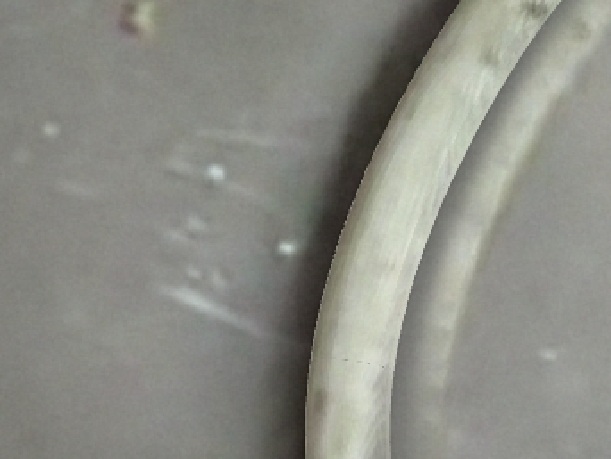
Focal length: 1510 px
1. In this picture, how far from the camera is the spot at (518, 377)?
around 17.2 cm
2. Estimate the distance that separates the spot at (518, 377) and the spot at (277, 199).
around 3.5 cm
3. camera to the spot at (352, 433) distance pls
around 15.7 cm
